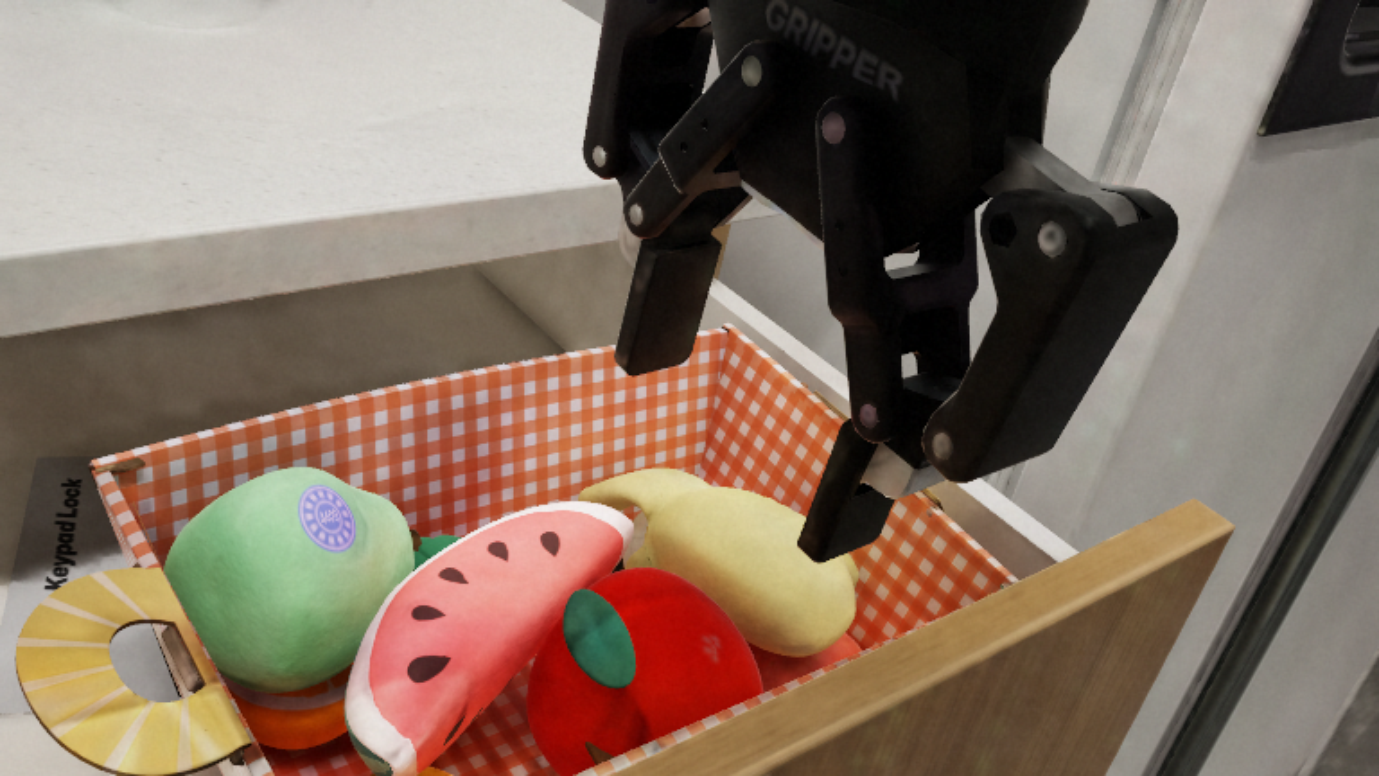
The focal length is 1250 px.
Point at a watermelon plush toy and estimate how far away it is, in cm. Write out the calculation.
Location: (467, 640)
Edge pixels: (417, 567), (524, 667)
Span in pixels = sqrt((524 - 417)^2 + (667 - 567)^2) = 146 px
Real span ≈ 5.0 cm
Depth = focal length * real span / span in pixels = 1250 * 5.0 / 146 = 42.8 cm
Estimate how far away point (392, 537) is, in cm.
42.4
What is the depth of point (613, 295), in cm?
66.0
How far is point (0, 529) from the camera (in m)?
0.508
